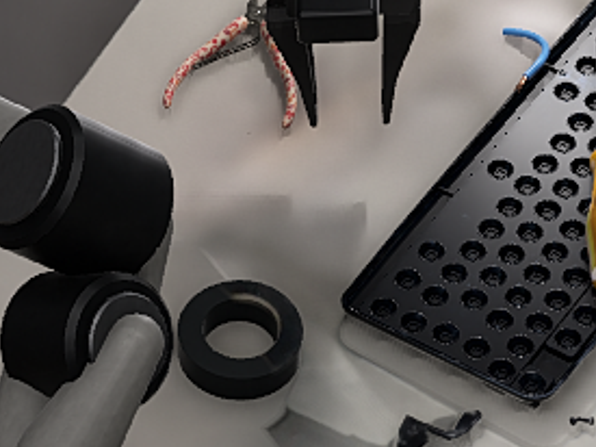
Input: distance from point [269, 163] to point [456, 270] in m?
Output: 0.13 m.
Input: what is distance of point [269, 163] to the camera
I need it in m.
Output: 1.85 m.
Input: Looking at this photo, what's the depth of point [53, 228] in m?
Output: 1.35 m.
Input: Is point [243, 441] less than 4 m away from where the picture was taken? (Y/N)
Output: Y.
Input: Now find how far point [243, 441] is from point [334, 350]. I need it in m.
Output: 0.08 m.
